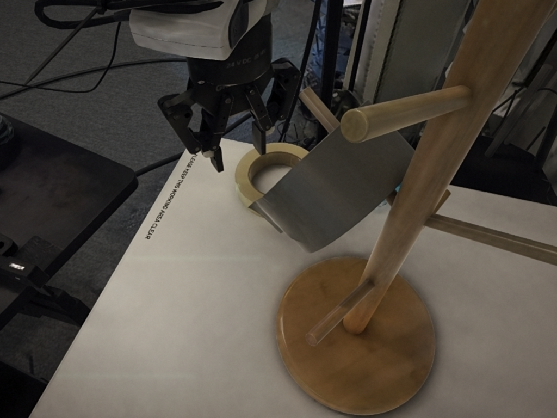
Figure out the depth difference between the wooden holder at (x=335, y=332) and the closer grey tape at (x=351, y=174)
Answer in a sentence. The gap is 6.9in.
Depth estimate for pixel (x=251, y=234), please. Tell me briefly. 18.8in from the camera.
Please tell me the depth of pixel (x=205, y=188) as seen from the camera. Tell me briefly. About 20.4in.
